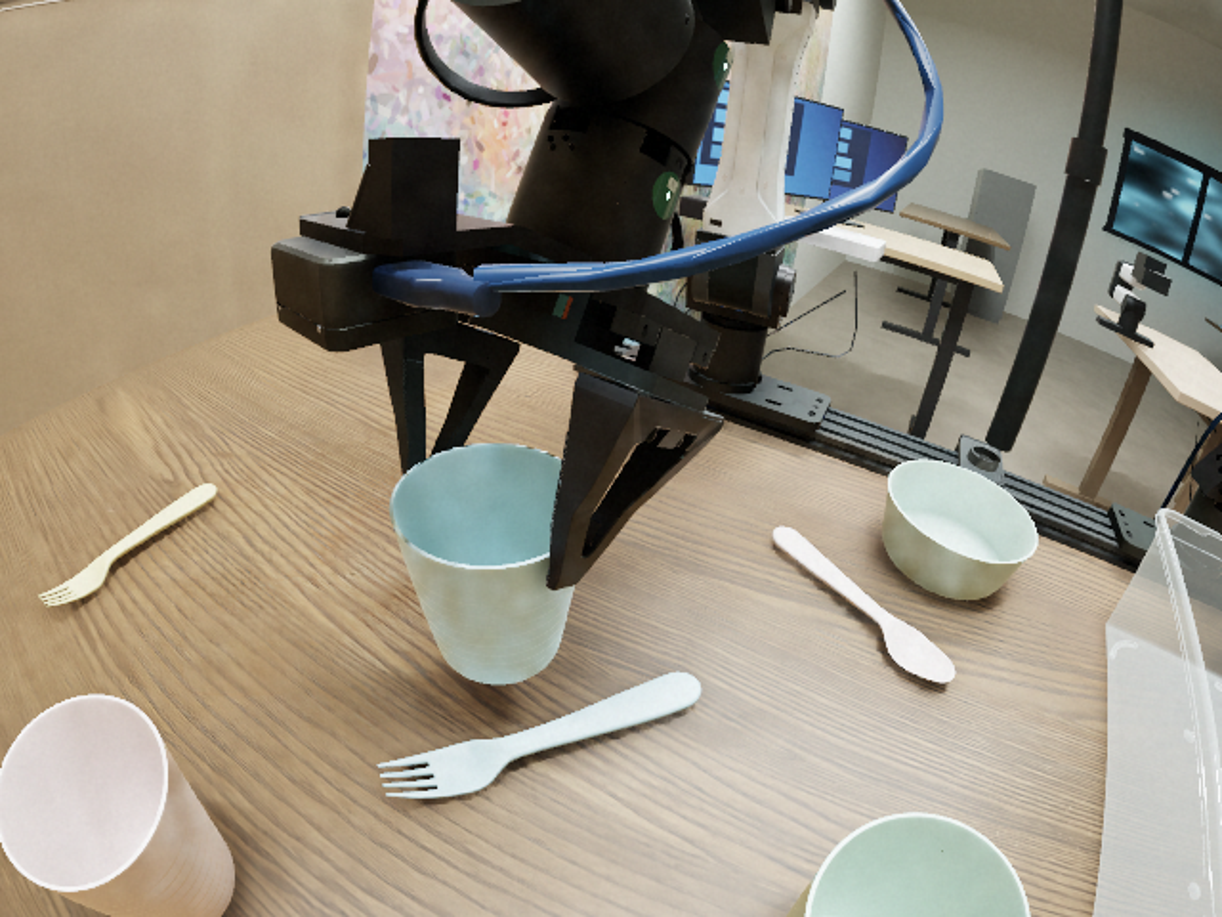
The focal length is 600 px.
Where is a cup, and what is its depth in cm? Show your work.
Location: (470, 551)
Endpoints: (470, 445), (495, 683)
Apparent span = √((495 - 470)² + (683 - 445)²) = 239 px
Physical span ≈ 10.1 cm
Distance from the camera = focal length × physical span / apparent span = 600 × 10.1 / 239 = 25.4 cm
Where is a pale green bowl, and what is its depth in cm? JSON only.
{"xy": [932, 524], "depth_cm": 41.8}
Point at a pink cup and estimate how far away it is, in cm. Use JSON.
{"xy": [88, 830], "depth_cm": 13.9}
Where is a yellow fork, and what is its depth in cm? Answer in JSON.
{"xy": [184, 505], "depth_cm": 34.9}
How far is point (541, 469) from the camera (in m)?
0.251
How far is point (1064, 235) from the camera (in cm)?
34.3
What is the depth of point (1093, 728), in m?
0.256
